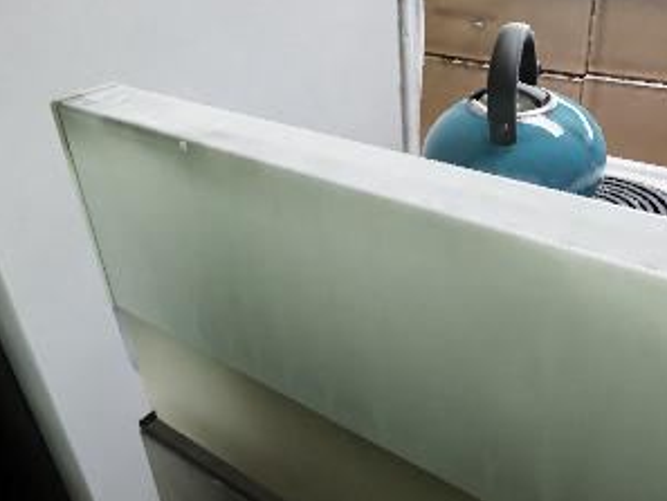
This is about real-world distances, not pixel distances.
Q1. How far apart, point to point, are the spot at (223, 320) and the spot at (636, 304)?
A1. 26.6 cm.

Q2. Let me know the depth of the spot at (102, 333).
A2. 81.8 cm.

Q3. Given the spot at (205, 463) and the spot at (636, 304), return the one farther from the camera.
A3. The spot at (205, 463).

Q4. how much farther is the spot at (387, 10) compared to the spot at (450, 490)
A4. 67.8 cm.

Q5. From this vantage point, how far off is the spot at (535, 407)?
A5. 30.4 cm.

Q6. Camera-to-spot at (223, 320) range?
A6. 44.6 cm.

